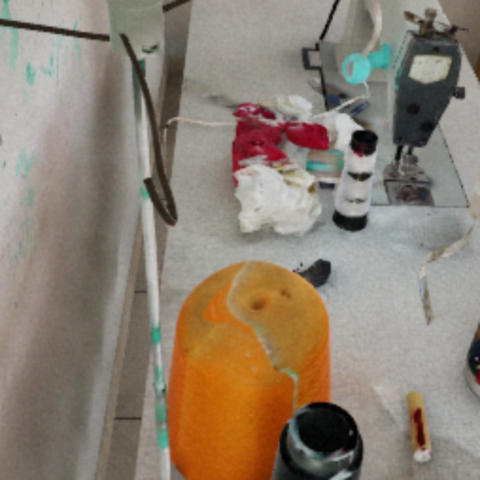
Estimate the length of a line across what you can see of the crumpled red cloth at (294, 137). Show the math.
Actual size ≈ 12.8 cm
Opposite edges: (234, 137), (328, 137)
Size in the image = 328 - 234 = 94 px
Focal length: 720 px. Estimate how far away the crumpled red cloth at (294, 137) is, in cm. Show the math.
Distance = focal length · actual size / size in the image = 720 · 12.8 / 94 = 98.0 cm
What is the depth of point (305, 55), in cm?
131.2
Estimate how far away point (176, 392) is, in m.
0.598
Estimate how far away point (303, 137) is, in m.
0.935
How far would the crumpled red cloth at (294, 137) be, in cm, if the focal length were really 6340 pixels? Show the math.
Distance = focal length · actual size / size in the image = 6340 · 12.8 / 94 = 863.3 cm
